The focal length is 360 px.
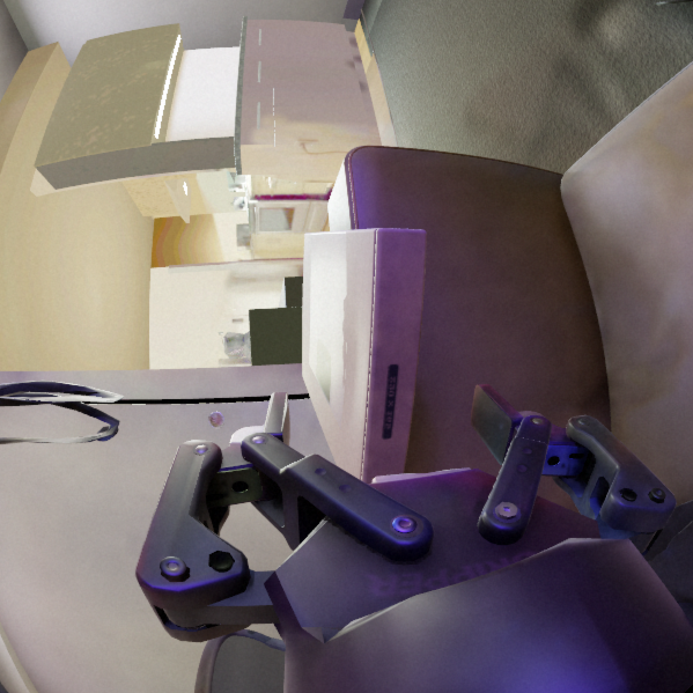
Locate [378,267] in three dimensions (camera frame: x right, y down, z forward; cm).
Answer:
(1.4, -3.4, 15.3)

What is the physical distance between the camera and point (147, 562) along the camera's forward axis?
5.8 centimetres

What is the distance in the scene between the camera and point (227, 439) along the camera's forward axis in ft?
4.531

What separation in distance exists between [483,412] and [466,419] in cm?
13.6

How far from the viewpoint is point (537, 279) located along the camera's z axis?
0.318 metres

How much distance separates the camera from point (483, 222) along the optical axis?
313 millimetres

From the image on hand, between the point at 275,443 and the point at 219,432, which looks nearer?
the point at 275,443

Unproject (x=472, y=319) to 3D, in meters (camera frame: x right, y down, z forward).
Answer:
(0.108, -0.022, 0.294)

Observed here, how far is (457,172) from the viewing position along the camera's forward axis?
316 millimetres

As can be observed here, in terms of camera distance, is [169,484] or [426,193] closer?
[169,484]

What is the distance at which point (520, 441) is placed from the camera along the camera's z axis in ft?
0.327

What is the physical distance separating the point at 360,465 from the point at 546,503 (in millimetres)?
120

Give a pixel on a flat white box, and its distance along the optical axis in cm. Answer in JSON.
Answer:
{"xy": [376, 302], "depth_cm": 15.7}

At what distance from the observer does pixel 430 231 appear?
0.298 m

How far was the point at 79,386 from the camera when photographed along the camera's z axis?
4.30 inches

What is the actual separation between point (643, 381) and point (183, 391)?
142.6 centimetres

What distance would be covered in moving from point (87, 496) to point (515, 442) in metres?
1.719

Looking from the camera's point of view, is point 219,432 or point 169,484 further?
point 219,432
